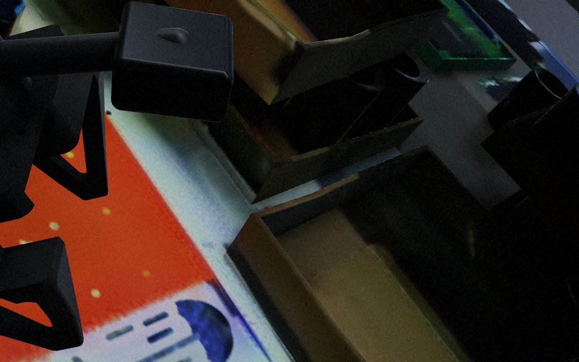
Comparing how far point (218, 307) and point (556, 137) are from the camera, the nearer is point (218, 307).
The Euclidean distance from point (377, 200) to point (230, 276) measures 27.8 cm.
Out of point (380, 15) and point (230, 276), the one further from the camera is point (380, 15).
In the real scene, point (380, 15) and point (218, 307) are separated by 45.6 cm, point to point.
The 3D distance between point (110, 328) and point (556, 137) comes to 56.0 cm.
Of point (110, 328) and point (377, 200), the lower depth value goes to point (110, 328).
